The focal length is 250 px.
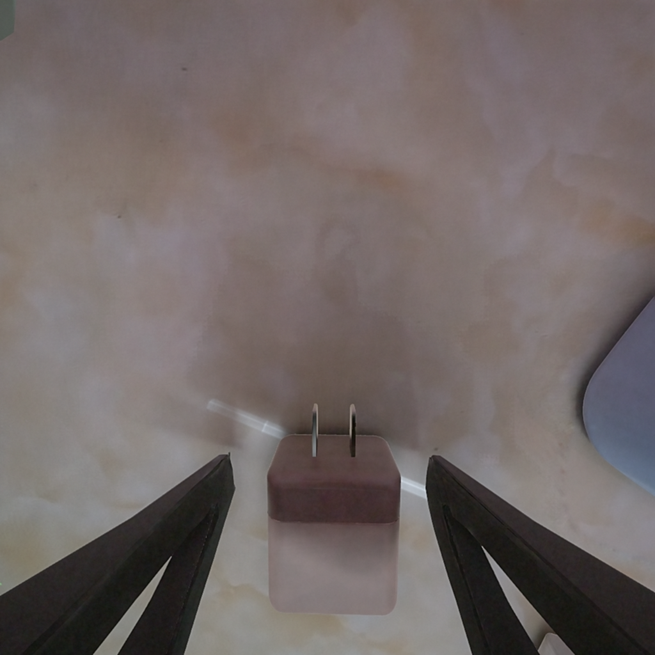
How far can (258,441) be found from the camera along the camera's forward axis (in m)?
0.100

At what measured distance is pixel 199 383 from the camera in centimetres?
9.9

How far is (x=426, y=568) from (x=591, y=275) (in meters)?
0.132

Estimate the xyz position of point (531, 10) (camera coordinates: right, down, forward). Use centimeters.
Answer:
(6.9, -10.7, 8.5)

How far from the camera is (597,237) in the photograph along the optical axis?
9.1 centimetres

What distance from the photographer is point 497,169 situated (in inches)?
3.53

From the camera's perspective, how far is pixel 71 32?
89 mm

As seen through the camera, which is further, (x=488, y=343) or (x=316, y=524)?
(x=488, y=343)

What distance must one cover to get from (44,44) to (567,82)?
18.4cm

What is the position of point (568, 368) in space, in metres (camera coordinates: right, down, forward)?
(0.091, 0.016, 0.095)

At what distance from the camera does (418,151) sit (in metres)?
0.090

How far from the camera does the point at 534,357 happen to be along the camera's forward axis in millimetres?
95

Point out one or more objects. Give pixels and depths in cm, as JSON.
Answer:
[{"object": "pink plug", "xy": [311, 565], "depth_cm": 7.4}]

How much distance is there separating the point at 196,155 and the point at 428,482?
142 mm

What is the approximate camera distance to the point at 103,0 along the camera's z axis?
0.287ft

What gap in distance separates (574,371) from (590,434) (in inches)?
0.89

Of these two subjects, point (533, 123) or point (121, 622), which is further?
point (121, 622)

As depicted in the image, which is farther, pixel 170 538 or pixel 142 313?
pixel 142 313
